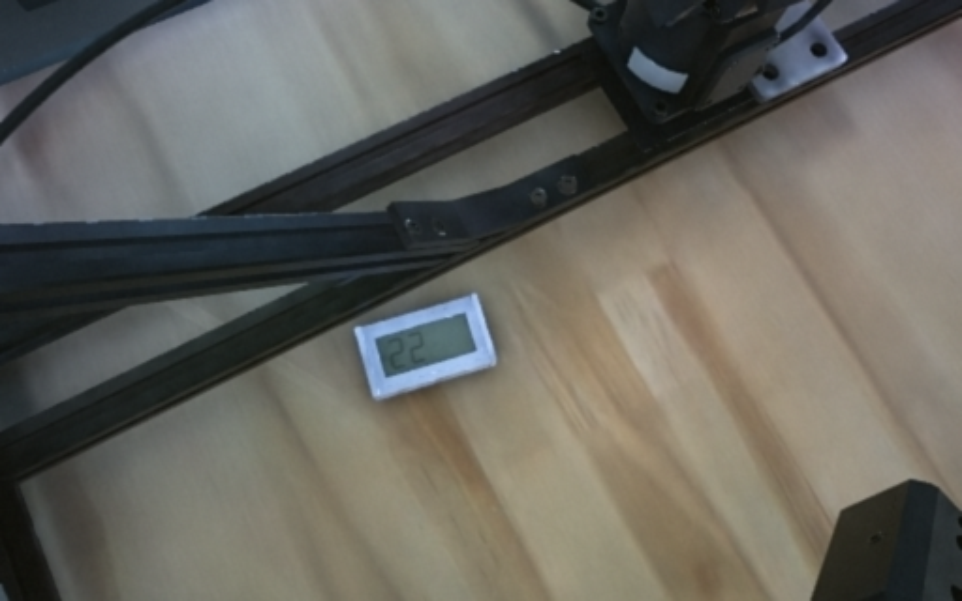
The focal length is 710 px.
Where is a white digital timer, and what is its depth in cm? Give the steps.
Pixel: (440, 342)
Endpoints: (364, 364), (486, 329)
Size in the image = sqrt((486 - 364)^2 + (364 - 329)^2) = 127 px
Physical size: about 5.8 cm
Depth = focal length * physical size / size in the image = 710 * 5.8 / 127 = 32.4 cm
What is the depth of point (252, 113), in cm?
36.5
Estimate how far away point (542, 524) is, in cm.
32.0
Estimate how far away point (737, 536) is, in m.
0.322
